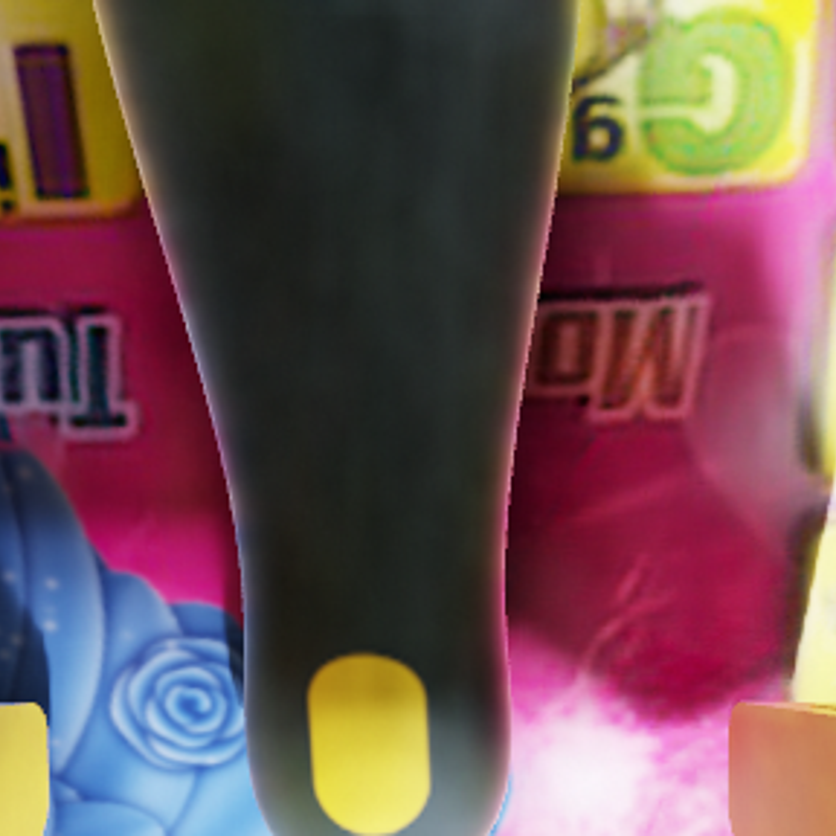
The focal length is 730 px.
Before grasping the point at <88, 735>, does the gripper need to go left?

Yep

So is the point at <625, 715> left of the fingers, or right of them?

Right

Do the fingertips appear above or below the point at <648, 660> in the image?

Below

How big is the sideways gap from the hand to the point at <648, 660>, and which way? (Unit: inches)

1.2 inches to the right

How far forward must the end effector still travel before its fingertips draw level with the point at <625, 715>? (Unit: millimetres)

10 millimetres

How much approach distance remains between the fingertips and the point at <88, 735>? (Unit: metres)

0.010 metres

